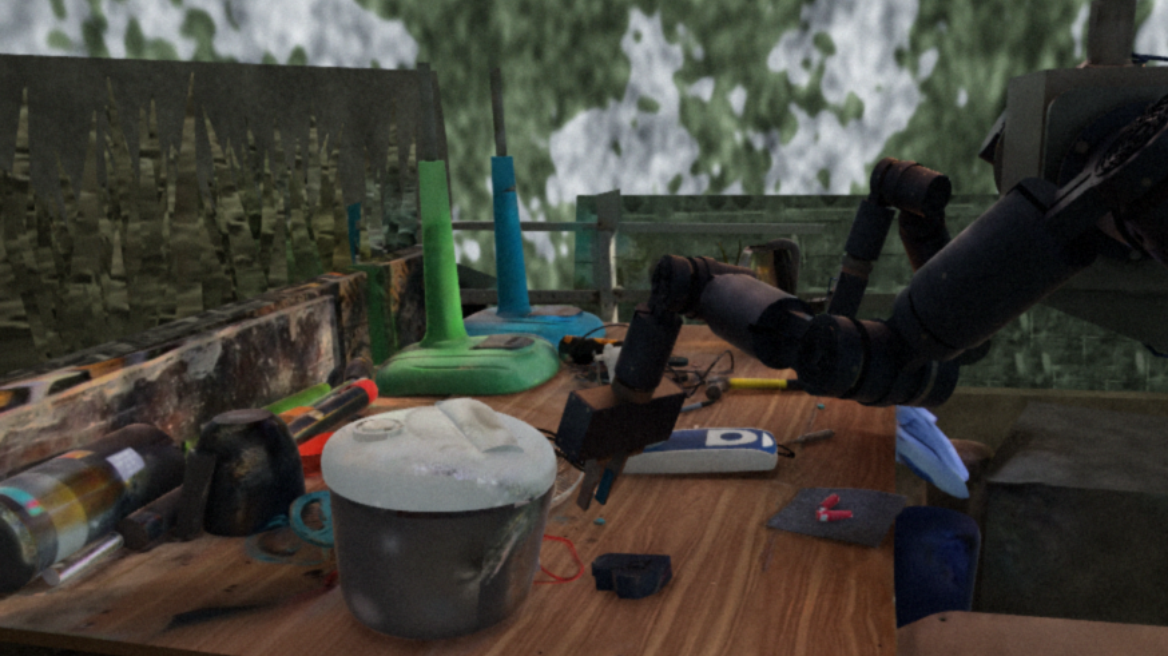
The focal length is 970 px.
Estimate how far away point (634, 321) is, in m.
1.100
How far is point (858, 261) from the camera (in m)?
1.512
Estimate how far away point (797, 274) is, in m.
2.172
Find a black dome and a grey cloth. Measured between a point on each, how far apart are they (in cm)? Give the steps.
Black dome: pixel (222, 472), depth ~ 121.4 cm
Grey cloth: pixel (861, 531), depth ~ 119.3 cm
Difference across the image ~ 79.5 cm
Depth difference = 121.4 - 119.3 = 2.1 cm
Total distance = sqrt(difference across the image**2 + depth difference**2) = sqrt(79.5**2 + 2.1**2) = 79.5 cm
